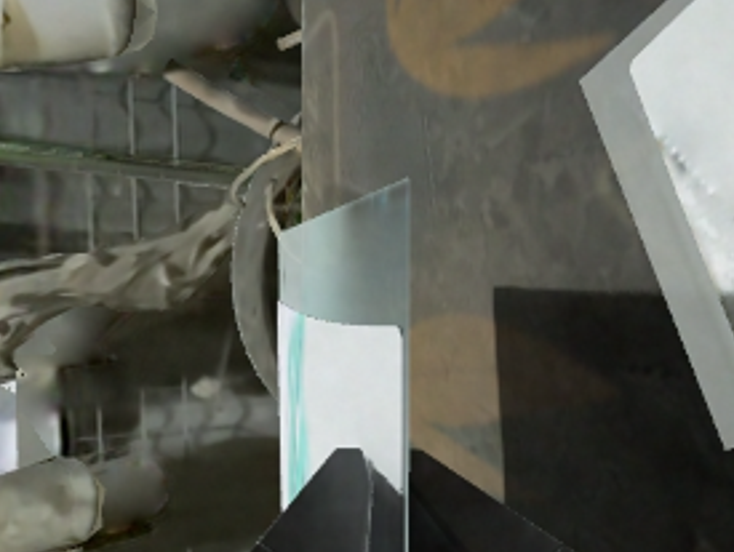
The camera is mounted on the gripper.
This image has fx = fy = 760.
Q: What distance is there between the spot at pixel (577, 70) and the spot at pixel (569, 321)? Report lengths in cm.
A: Best guess: 6.5 centimetres.
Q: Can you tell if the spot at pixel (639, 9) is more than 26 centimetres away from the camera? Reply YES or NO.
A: NO
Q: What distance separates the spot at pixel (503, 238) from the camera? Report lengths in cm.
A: It's 23.7 centimetres away.
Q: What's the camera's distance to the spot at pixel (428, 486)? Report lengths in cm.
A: 8.9 centimetres or so.
